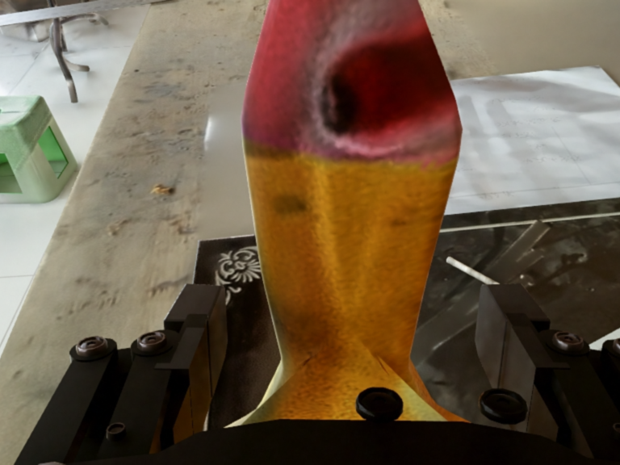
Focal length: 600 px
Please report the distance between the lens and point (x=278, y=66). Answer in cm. 9 centimeters
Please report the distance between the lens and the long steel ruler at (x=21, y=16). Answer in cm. 75 centimeters
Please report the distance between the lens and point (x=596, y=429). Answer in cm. 8 centimeters
